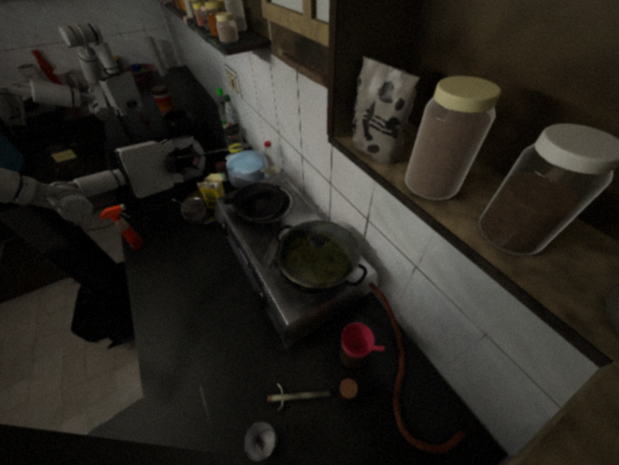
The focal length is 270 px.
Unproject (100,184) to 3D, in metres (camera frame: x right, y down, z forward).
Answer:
(-0.596, -0.135, 0.766)

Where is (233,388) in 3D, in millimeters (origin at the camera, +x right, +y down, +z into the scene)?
(-221, 456, 785)

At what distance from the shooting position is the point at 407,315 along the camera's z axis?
825 mm

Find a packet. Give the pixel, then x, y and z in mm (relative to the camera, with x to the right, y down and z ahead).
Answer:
(394, 108), at (118, -172, 373)

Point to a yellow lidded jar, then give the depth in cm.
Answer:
[448,134], 30.9 cm

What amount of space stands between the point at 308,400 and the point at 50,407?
1.665m

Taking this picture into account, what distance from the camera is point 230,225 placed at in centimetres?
102.7

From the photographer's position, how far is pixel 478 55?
376 mm

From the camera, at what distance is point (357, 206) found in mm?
822

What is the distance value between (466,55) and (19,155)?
1505mm

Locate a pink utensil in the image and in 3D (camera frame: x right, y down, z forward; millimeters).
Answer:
[352,344], at (123, 324, 776)

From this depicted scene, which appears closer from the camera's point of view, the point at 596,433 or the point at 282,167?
the point at 596,433

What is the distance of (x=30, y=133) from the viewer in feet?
6.184

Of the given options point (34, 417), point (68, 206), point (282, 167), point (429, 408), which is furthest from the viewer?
point (34, 417)

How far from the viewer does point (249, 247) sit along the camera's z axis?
0.946 m

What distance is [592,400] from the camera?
22.0 cm

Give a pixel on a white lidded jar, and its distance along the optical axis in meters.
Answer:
(539, 179), 0.252 meters

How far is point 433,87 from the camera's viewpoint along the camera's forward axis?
17.91 inches

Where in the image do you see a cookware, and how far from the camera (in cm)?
(318,255), 77.0 cm

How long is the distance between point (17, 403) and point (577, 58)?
99.91 inches

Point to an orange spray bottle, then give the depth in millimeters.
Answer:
(133, 236), 1091 millimeters

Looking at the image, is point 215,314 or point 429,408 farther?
point 215,314

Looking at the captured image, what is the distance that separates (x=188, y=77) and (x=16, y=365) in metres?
2.449
